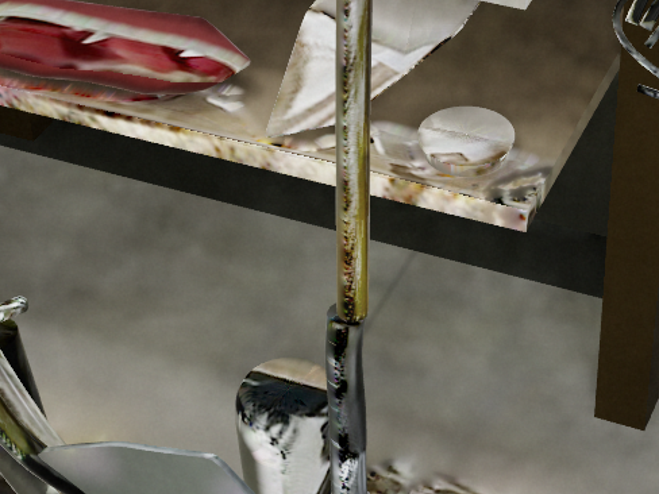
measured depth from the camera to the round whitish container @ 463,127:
1.15 meters
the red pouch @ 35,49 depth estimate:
1.22 meters
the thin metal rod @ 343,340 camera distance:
1.12 meters
